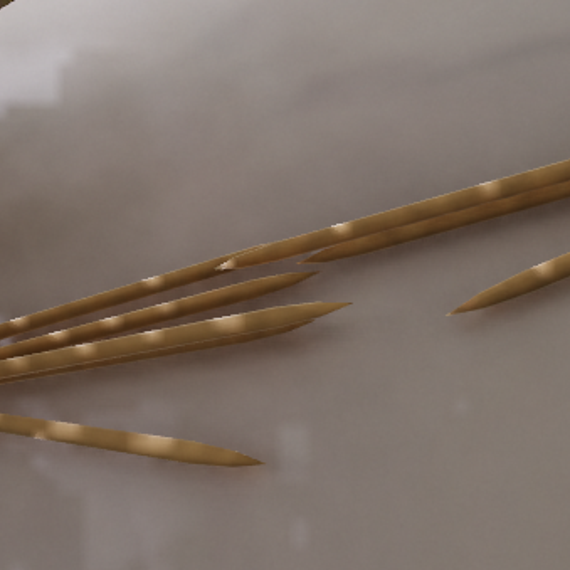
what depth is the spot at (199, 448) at 71 millimetres
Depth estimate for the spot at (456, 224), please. 79 millimetres
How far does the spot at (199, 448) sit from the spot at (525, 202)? 43 millimetres
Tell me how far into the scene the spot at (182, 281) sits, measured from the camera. 95 millimetres
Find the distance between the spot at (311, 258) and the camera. 85 millimetres
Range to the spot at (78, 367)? 91 millimetres
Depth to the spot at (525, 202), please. 76 millimetres
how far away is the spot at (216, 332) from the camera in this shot 80 millimetres
